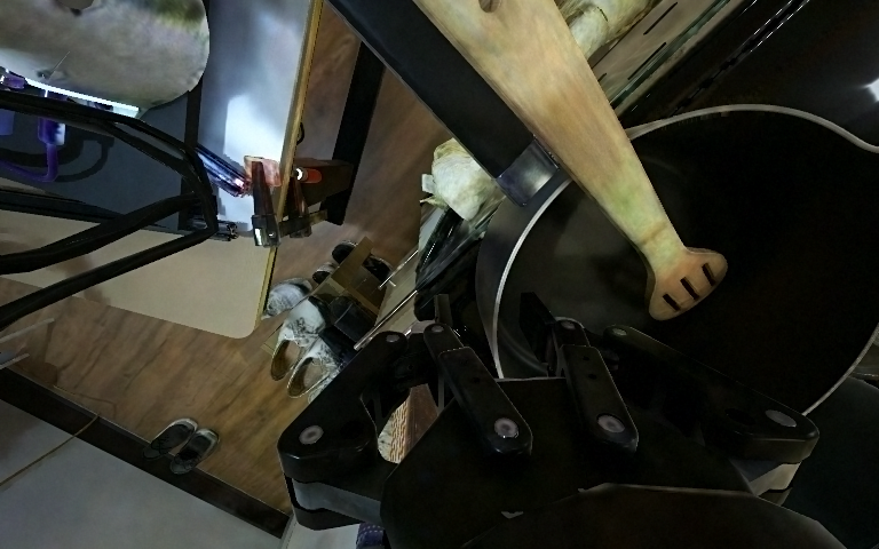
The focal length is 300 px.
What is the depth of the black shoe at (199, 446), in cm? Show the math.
Physical size ≈ 26.2 cm
Edge pixels: (174, 472), (215, 431)
Apparent size = √((215 - 174)² + (472 - 431)²) = 58 px
Distance from the camera = focal length · physical size / apparent size = 300 · 26.2 / 58 = 135.5 cm
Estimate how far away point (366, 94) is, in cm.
91.8
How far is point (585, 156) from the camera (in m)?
0.117
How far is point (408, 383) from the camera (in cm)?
12.0
